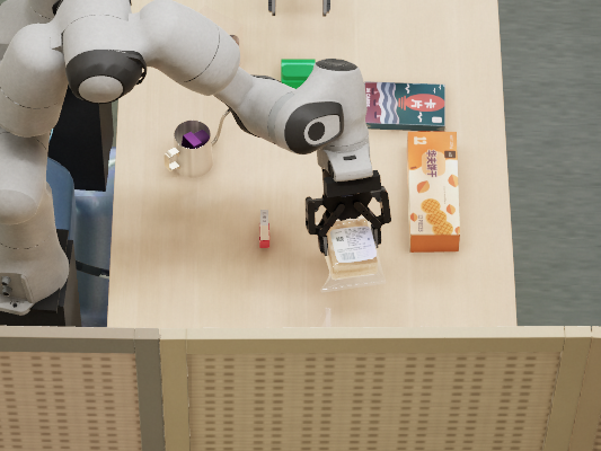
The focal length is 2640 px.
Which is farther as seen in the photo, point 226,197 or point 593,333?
point 226,197

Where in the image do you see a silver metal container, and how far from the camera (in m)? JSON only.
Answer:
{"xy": [197, 159], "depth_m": 4.637}

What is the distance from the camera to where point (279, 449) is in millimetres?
3531

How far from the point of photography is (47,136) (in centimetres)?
428.1

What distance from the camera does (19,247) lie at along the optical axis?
440.5 cm

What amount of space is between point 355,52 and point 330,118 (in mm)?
626

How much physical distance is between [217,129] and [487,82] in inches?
19.82

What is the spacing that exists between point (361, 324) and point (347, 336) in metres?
1.203

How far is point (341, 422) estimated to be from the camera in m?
3.477

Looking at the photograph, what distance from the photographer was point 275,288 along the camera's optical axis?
4.541 meters

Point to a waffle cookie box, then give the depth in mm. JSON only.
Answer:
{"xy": [432, 169], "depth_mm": 4627}

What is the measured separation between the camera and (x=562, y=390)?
340.2cm

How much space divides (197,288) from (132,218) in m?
0.188

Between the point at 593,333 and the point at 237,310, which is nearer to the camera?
the point at 593,333

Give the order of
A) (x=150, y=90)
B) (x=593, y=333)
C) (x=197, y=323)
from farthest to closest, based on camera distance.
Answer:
(x=150, y=90) → (x=197, y=323) → (x=593, y=333)

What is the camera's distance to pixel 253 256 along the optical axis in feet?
15.021

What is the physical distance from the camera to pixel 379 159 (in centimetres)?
470.5

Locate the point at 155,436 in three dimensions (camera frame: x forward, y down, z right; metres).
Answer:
(3.483, 0.279, -0.192)

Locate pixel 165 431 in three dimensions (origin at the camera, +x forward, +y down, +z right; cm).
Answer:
(347.1, 27.1, -17.8)
